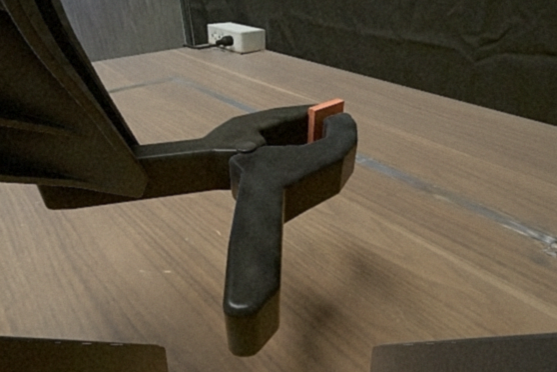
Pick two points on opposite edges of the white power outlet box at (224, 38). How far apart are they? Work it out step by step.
Real span ≈ 7.1 cm
Edge pixels: (223, 51), (226, 23)
Span in pixels = √((226 − 223)² + (51 − 23)²) = 28 px
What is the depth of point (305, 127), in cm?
21.0
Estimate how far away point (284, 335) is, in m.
0.22
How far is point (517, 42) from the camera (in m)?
0.49
